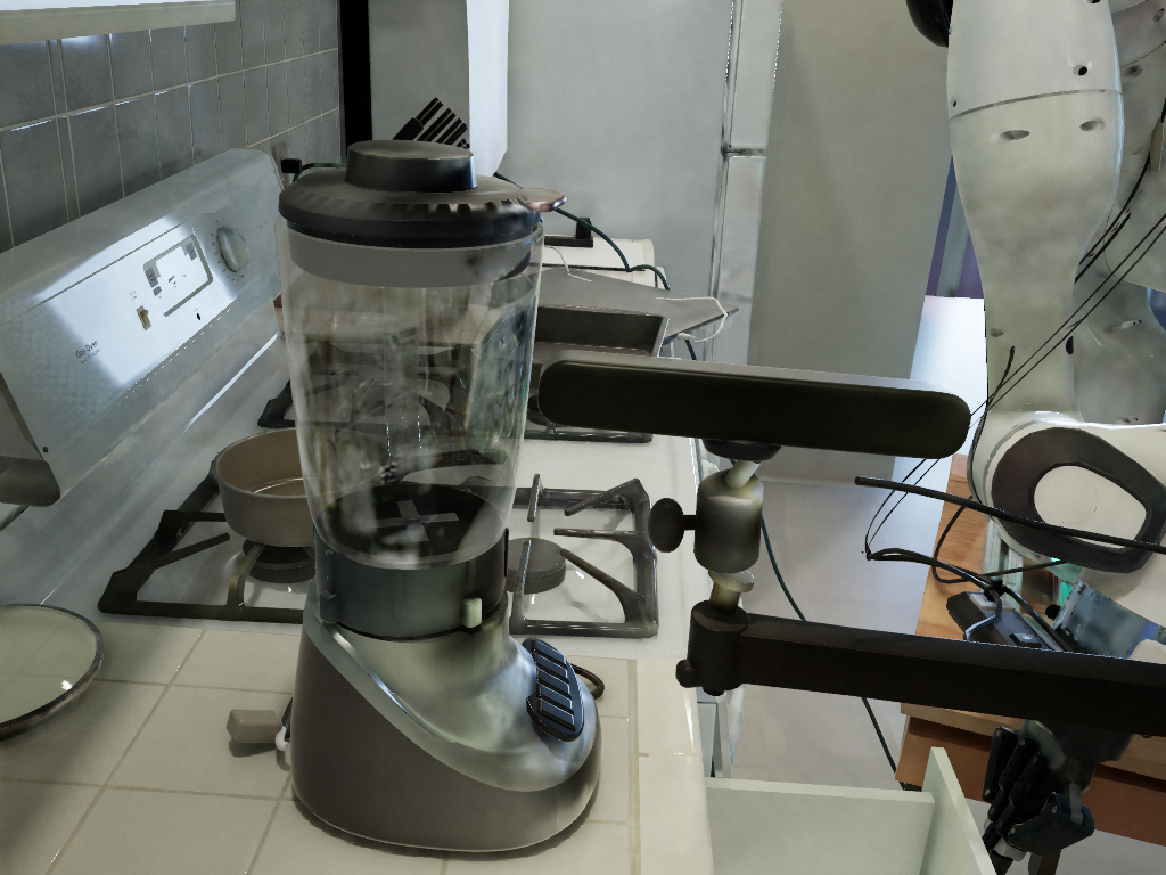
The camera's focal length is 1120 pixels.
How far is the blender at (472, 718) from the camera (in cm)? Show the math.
Real span ~ 19.1 cm
Endpoints: (292, 706), (600, 728)
Span in pixels = sqrt((600 - 292)**2 + (728 - 706)**2) = 309 px
Depth = focal length * real span / span in pixels = 1120 * 19.1 / 309 = 69.2 cm
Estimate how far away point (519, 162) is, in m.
2.237
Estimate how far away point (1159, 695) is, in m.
0.470
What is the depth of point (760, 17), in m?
2.130
